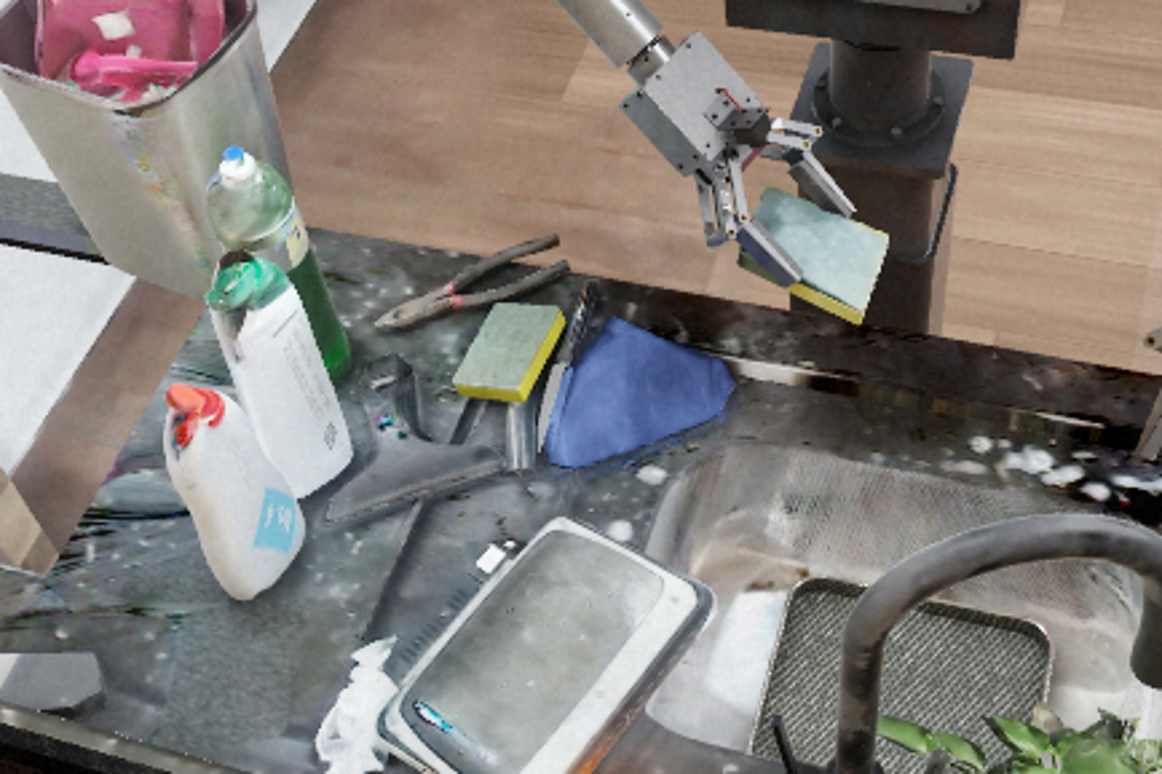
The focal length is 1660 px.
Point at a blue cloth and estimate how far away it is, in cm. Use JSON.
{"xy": [625, 376], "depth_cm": 155.2}
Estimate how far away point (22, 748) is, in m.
1.40
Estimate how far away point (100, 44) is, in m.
1.54
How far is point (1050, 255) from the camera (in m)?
2.79
